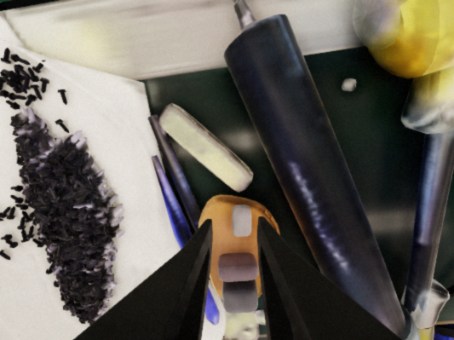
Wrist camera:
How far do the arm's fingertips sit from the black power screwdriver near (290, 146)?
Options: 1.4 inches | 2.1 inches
2.1 inches

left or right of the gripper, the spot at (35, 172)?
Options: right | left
left

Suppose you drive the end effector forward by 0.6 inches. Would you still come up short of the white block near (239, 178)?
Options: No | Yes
Yes

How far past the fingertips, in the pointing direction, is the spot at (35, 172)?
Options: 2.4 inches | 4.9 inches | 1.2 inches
1.2 inches

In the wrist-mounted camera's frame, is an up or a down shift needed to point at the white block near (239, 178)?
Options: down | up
up

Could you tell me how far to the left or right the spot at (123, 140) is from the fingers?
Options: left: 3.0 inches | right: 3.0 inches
left: 3.0 inches

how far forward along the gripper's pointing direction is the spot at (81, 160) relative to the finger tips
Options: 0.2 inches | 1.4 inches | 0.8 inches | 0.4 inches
1.4 inches

